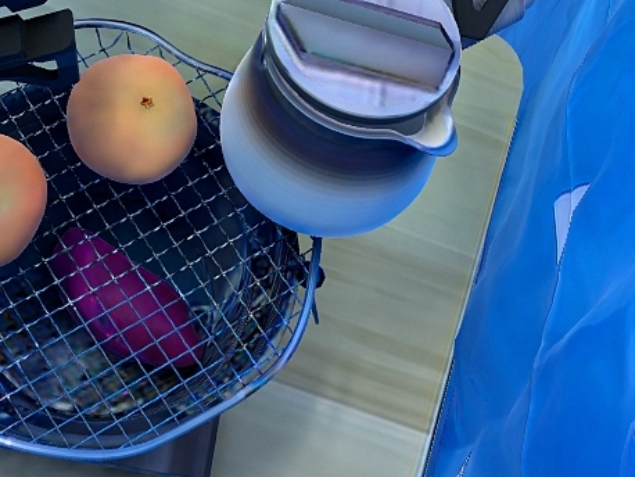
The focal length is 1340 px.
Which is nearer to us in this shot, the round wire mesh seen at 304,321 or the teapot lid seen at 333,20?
the teapot lid
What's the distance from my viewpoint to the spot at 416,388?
37.8 in
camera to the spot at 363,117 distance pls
25.0 in
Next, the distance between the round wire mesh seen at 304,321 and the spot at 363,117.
6.8 in
